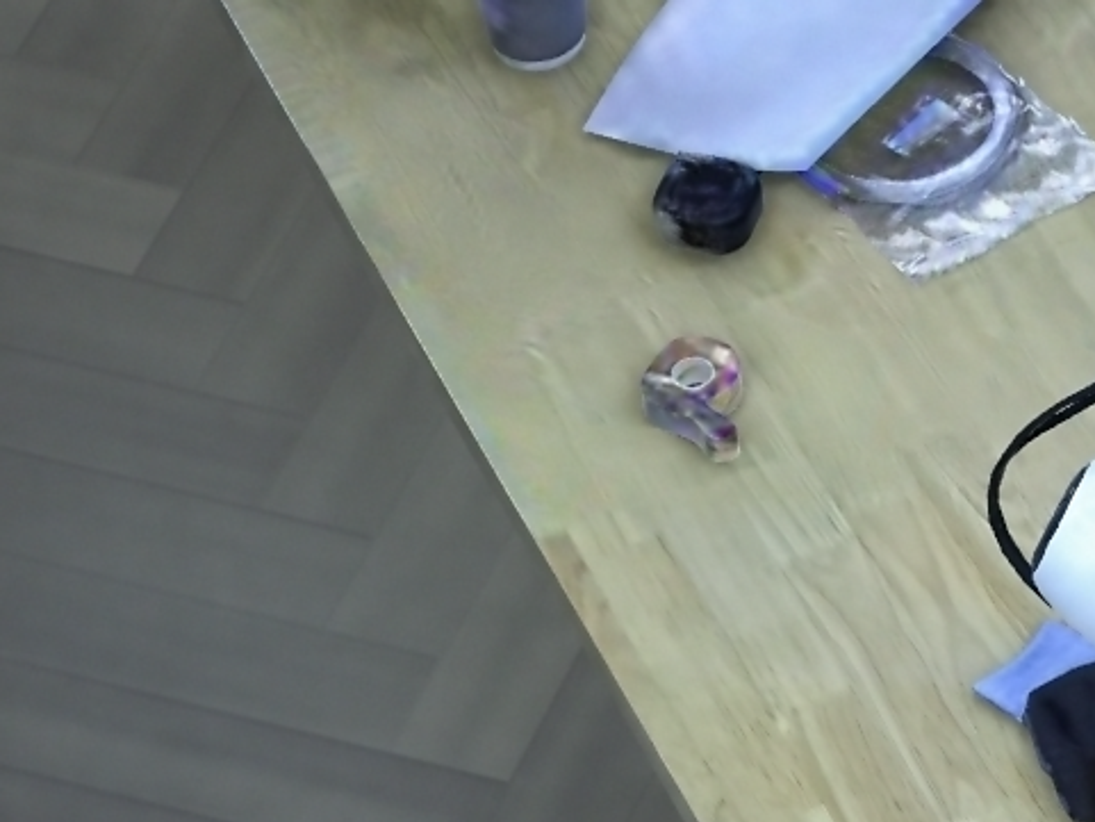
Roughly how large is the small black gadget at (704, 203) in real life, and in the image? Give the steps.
Actual size ~ 6.6 cm
Edges: (655, 194), (760, 214)
Size in pixels = sqrt((760 - 655)**2 + (214 - 194)**2) = 107 px
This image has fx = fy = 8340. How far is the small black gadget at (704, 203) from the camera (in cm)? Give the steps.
Distance = focal length * actual size / size in pixels = 8340 * 6.6 / 107 = 514.4 cm
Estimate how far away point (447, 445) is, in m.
5.990
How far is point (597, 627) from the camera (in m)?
4.951
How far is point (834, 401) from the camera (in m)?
5.061
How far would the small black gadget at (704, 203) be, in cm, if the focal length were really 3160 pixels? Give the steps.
Distance = focal length * actual size / size in pixels = 3160 * 6.6 / 107 = 194.9 cm
